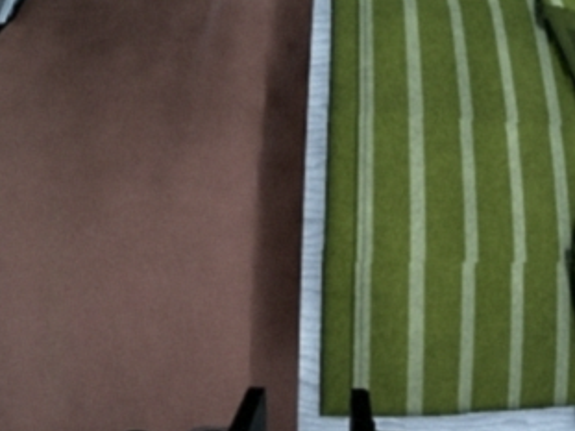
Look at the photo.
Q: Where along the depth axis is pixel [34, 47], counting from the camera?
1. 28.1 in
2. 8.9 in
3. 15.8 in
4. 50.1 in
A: 3
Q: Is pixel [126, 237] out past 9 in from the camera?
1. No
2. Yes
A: 2
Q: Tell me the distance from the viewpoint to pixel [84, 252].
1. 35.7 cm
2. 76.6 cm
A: 1
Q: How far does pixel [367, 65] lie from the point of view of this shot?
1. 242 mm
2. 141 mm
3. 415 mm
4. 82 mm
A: 1
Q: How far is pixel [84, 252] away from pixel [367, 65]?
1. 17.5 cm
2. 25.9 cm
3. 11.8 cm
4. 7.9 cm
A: 2
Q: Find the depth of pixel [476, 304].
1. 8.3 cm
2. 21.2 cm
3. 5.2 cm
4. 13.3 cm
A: 2
